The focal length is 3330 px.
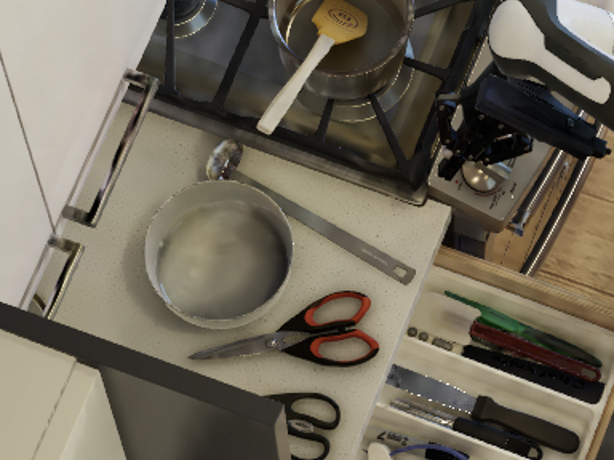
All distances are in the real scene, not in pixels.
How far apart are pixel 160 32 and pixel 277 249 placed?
1.091 feet

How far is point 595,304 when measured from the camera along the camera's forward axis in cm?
398.7

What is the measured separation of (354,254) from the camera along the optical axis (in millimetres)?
3944

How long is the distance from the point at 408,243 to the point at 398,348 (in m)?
0.167

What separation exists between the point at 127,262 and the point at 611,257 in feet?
3.782

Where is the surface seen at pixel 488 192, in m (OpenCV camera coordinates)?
(0.216, -0.045, 3.959)

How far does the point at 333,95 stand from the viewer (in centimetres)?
393.9

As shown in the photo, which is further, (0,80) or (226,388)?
(0,80)

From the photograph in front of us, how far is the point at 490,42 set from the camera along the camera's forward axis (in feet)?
11.474

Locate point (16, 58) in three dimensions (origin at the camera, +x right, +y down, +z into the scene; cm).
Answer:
(-26.3, -15.6, 302.2)

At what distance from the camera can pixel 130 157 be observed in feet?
13.112

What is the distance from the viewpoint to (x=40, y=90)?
10.315ft

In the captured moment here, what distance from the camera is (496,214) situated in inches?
155.75

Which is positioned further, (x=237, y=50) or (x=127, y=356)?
(x=237, y=50)

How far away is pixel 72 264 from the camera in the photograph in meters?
3.373

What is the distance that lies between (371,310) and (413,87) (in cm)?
30.3

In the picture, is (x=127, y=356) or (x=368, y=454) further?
(x=368, y=454)
